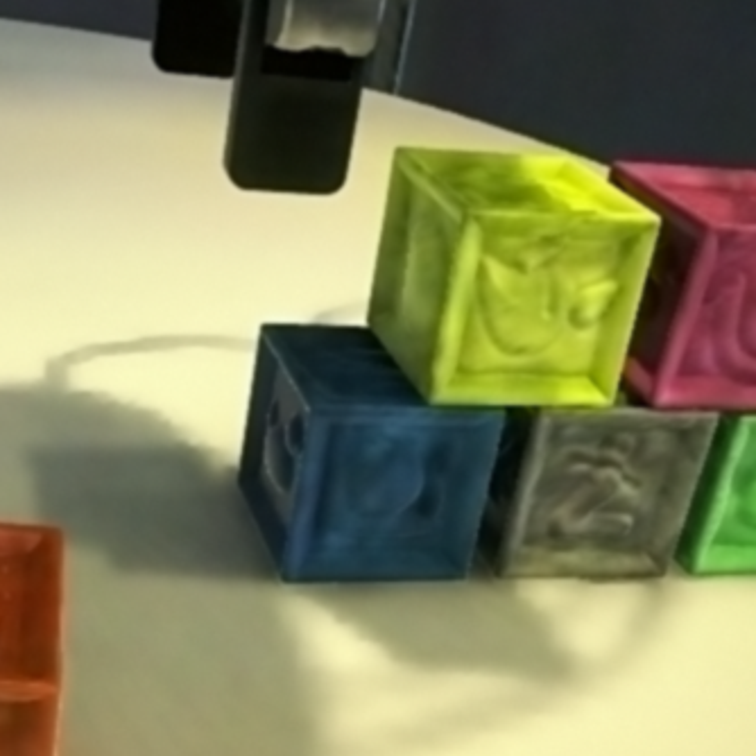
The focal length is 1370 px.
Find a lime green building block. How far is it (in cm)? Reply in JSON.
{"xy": [469, 254], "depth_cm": 33.8}
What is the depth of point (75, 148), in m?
0.732
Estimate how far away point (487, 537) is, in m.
0.393
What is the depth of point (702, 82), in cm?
133.6
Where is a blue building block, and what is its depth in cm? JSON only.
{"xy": [381, 503], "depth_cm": 36.5}
